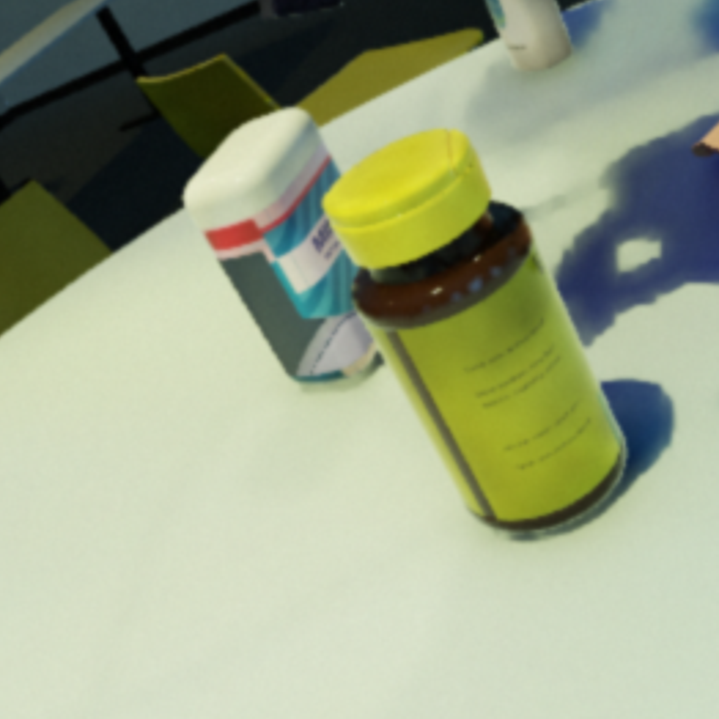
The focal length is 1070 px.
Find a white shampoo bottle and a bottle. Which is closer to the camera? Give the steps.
White shampoo bottle: at (522, 23), depth ~ 56.3 cm
Bottle: at (528, 407), depth ~ 27.5 cm
Depths: 27.5 < 56.3
Answer: bottle
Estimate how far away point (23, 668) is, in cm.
37.3
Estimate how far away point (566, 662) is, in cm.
26.1
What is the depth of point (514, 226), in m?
0.267
